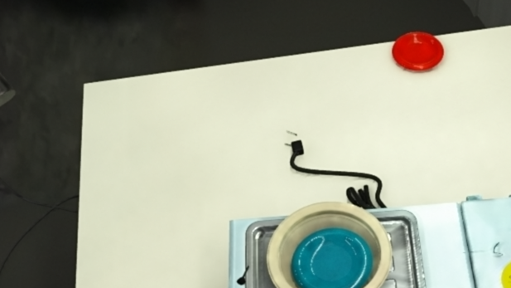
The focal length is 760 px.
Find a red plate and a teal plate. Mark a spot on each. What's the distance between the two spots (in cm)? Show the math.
Red plate: at (407, 53), depth ≈ 146.7 cm
Teal plate: at (318, 260), depth ≈ 99.1 cm
Offset in the image plane ≈ 39.2 cm
Depth offset = 146.7 - 99.1 = 47.6 cm
Distance = sqrt(offset in the image plane^2 + depth offset^2) = sqrt(39.2^2 + 47.6^2) = 61.7 cm
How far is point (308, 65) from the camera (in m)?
1.460
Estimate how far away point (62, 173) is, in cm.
229.1
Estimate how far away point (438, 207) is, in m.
1.037
